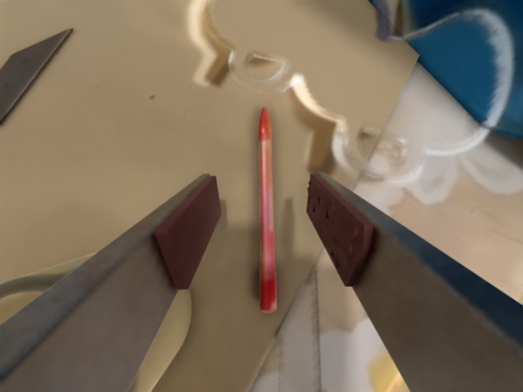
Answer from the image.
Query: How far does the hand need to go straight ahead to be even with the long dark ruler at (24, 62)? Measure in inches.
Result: Close to 3.7 inches.
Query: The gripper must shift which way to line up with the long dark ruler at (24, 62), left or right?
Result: Left, that's it.
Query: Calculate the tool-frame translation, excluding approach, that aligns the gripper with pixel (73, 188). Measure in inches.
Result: You'd move 5.9 inches left and 0.6 inches down.
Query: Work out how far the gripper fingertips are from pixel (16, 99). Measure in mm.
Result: About 222 millimeters.
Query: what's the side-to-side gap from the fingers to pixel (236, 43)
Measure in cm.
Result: From here, 2.2 centimeters left.
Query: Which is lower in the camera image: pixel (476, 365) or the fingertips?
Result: In the camera image, pixel (476, 365) appears lower than the fingertips.
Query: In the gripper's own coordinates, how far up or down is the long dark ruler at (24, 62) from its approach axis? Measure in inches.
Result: Move 3.1 inches up.
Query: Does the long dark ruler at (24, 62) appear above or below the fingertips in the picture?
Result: In the picture, the long dark ruler at (24, 62) is above the fingertips.
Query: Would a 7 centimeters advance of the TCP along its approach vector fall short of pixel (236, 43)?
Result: yes
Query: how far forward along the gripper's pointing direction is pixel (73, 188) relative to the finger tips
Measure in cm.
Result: Roughly 4.3 centimeters ahead of the tips.
